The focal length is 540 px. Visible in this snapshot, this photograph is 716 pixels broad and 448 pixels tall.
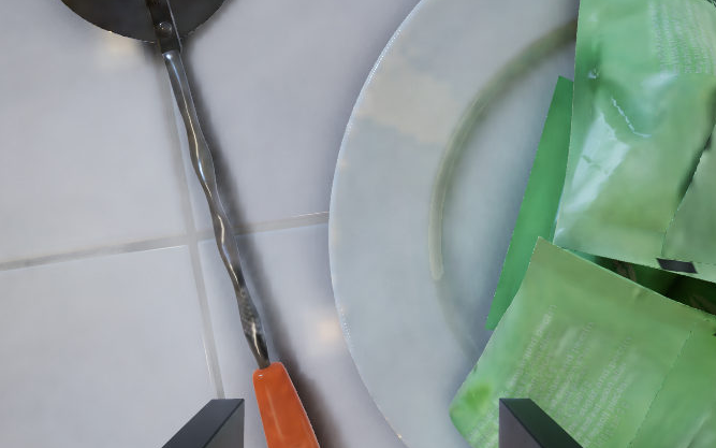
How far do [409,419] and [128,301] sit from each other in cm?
11.0

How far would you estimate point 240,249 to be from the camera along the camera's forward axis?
7.72 inches

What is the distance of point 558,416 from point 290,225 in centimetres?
10.7

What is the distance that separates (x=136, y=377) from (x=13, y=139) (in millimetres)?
97

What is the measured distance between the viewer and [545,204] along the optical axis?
172 millimetres

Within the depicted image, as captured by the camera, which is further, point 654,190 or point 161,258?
point 161,258

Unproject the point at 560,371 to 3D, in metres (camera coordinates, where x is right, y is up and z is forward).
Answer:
(0.055, -0.040, 0.145)

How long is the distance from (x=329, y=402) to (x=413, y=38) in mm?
132

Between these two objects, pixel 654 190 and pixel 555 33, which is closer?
pixel 654 190

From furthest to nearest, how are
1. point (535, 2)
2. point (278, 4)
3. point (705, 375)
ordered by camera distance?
point (278, 4)
point (535, 2)
point (705, 375)

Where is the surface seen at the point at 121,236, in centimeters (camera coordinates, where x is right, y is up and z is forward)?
(-8.6, -0.5, 19.7)

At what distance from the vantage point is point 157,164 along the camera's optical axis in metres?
0.194

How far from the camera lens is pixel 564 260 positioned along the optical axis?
0.133m

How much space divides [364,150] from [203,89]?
0.066 m

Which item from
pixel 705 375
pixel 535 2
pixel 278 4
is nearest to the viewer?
pixel 705 375

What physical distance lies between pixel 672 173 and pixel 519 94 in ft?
0.191

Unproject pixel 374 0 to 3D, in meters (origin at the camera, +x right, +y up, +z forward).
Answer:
(0.006, 0.077, 0.185)

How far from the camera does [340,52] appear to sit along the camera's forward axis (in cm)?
18.7

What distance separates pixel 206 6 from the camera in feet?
0.604

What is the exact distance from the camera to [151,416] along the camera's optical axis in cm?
20.5

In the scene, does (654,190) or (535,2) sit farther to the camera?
(535,2)

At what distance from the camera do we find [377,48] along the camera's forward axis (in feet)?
0.611

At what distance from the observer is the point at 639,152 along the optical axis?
5.38 inches
